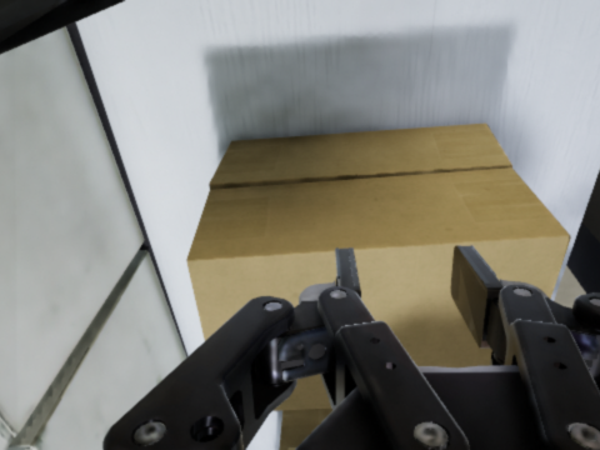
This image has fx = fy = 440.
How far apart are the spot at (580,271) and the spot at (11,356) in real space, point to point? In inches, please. 33.2 in.
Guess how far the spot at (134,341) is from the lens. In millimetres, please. 419 mm.
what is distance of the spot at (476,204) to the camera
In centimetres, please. 27.1 cm.
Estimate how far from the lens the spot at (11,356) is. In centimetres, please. 28.0 cm.
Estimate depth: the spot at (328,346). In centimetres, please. 12.0 cm.
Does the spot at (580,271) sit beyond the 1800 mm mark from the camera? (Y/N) N.
